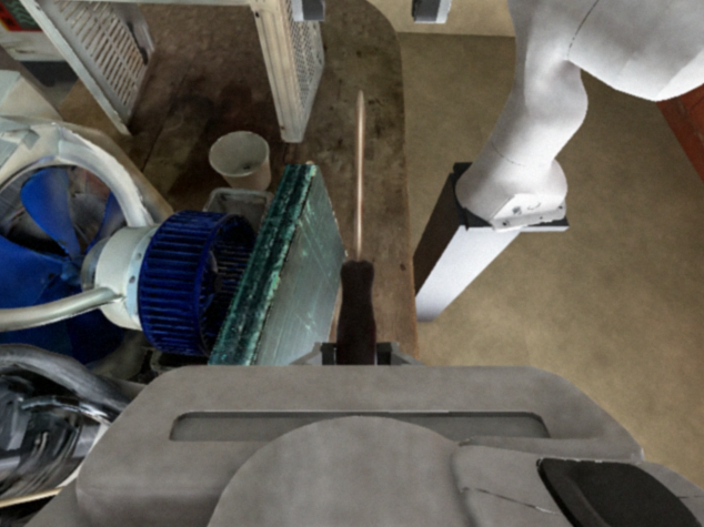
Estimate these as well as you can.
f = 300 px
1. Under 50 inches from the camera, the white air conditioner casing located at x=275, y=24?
Yes
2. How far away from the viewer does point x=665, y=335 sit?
Approximately 52.2 inches.
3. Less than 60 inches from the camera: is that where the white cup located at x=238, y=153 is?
Yes
